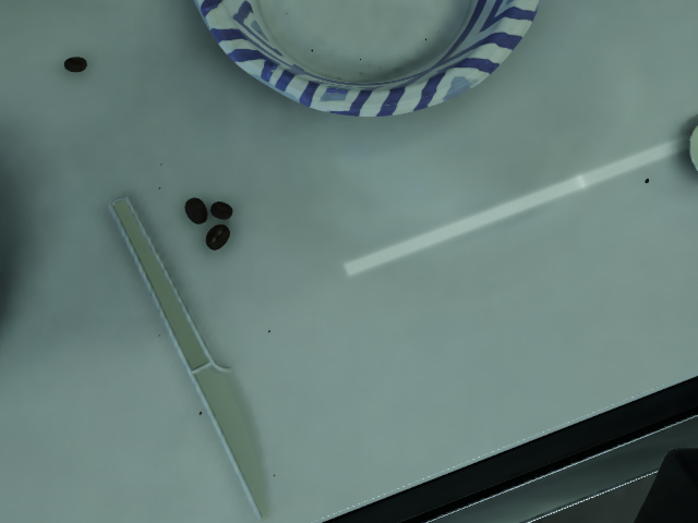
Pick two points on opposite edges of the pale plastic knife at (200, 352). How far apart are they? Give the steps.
Actual span ≈ 14.0 cm
Edge pixels: (126, 196), (268, 494)
Span in pixels = √((268 - 126)² + (494 - 196)²) = 330 px
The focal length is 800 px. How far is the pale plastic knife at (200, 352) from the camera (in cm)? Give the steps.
Depth = focal length · actual span / span in pixels = 800 · 14.0 / 330 = 33.9 cm
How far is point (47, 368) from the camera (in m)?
0.340
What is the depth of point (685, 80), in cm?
35.3
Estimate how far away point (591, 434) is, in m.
0.386
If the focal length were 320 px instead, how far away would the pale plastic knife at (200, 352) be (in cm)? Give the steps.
Depth = focal length · actual span / span in pixels = 320 · 14.0 / 330 = 13.6 cm
